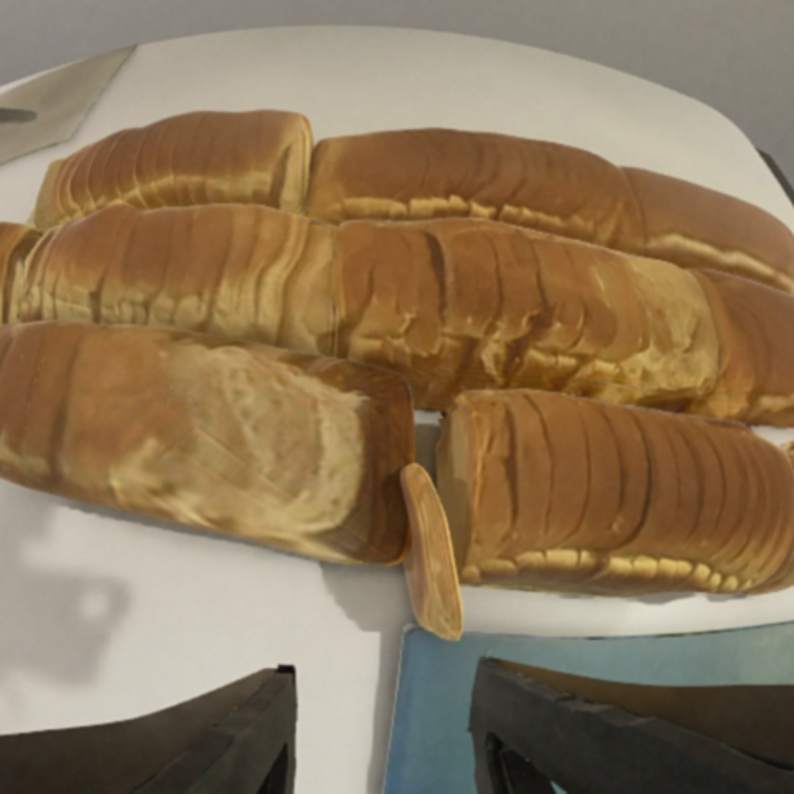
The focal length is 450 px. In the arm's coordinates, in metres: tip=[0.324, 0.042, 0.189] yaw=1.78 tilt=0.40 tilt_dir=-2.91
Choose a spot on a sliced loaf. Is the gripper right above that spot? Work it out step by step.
Sliced loaf: pixel (652, 478)
Going straight down, the gripper lands at: (364, 618)
Offset right in the picture ≈ 0.149 m
Offset up in the picture ≈ 0.061 m
Picture right, in the arm's axes = (cos(yaw), sin(yaw)) = (cos(1.78), sin(1.78)) = (-0.208, 0.978)
Picture up, in the arm's axes = (-sin(yaw), cos(yaw)) = (-0.978, -0.208)
Move = offset right × picture right + offset up × picture up = 0.149 × (-0.208, 0.978) + 0.061 × (-0.978, -0.208) = (-0.091, 0.133) m
Goal = tip + move = (0.324, 0.042) + (-0.091, 0.133) = (0.233, 0.175) m
Distance to move = √((-0.091)² + 0.133²) = 0.161 m
Lined up (within 0.02 m)? 0.161 ≥ 0.02, so no
